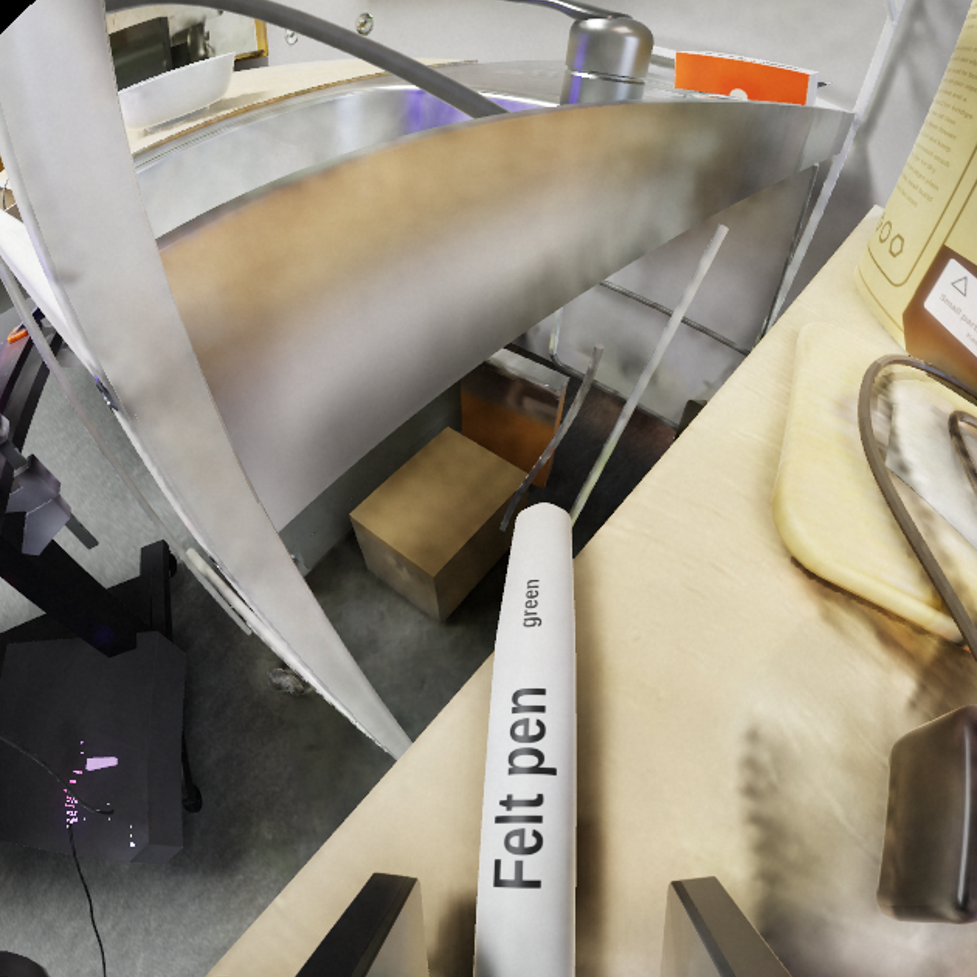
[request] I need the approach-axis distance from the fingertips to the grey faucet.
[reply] 1.9 centimeters
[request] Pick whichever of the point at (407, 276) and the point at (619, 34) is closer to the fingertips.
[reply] the point at (407, 276)
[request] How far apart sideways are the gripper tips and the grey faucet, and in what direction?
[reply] left 8.9 centimeters
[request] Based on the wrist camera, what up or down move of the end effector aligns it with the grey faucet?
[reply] up 28.0 centimeters
